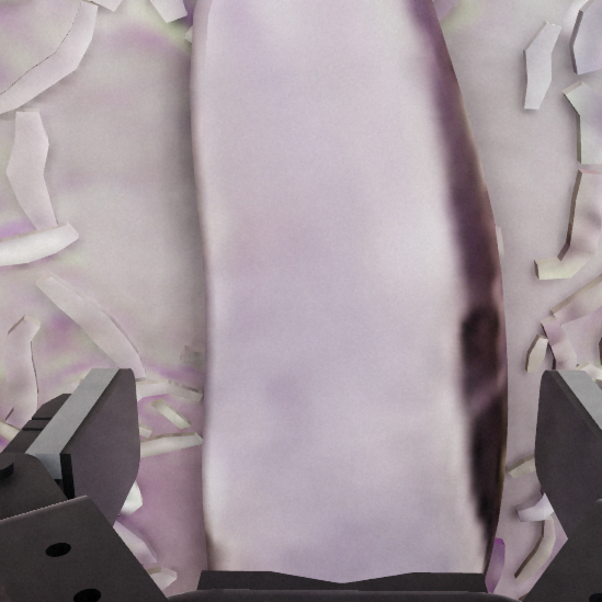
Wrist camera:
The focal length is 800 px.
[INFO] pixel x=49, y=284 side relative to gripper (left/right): left
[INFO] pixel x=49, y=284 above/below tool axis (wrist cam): up: 2.2 cm
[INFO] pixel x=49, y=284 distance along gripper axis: 0.9 cm
